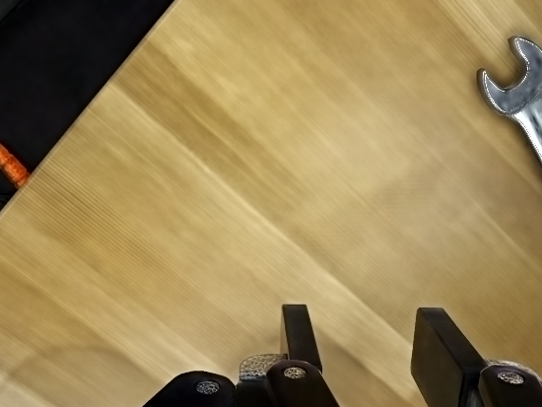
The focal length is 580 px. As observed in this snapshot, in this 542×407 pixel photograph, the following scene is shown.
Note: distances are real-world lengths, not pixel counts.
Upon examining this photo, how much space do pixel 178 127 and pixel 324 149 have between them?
7.5 cm

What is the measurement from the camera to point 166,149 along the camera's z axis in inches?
11.48

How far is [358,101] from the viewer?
0.301m

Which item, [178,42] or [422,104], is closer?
[178,42]

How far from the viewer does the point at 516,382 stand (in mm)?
120

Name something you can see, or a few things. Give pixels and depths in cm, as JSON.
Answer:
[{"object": "silver wrench", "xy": [538, 130], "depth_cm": 31.2}]

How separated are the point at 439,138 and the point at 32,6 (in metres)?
0.839

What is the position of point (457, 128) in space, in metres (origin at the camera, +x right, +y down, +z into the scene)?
(0.096, -0.038, 0.312)

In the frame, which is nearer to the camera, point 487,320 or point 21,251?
point 21,251

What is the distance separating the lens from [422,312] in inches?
6.37

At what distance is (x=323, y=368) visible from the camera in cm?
33.1

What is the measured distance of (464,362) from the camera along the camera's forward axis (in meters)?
0.135

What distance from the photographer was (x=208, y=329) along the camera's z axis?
315mm

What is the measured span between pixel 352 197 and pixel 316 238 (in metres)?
0.029

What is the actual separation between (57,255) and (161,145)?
79mm

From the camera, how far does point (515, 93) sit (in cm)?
30.5

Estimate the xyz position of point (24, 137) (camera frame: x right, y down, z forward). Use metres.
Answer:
(-0.425, -0.113, 0.981)
